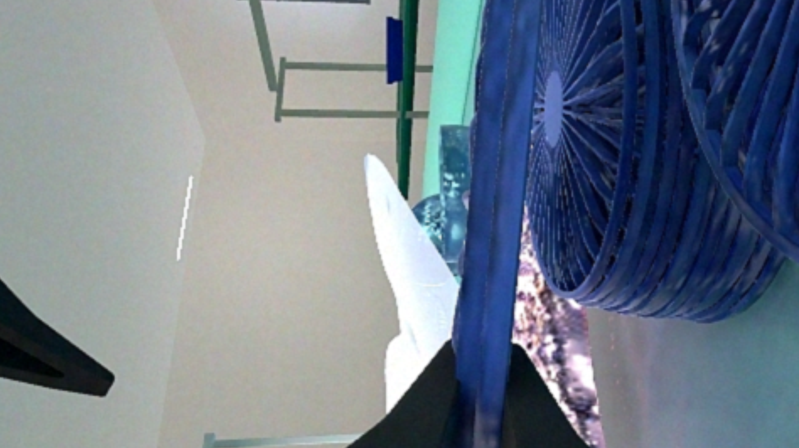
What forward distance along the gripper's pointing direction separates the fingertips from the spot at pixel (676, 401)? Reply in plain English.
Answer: Close to 126 mm.
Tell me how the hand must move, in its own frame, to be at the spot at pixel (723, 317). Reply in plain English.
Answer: Shift 78 mm right, 63 mm down and 103 mm forward.
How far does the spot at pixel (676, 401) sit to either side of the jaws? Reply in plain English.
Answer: That's 75 mm right.
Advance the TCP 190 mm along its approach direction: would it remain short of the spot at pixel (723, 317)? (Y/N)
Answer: N.
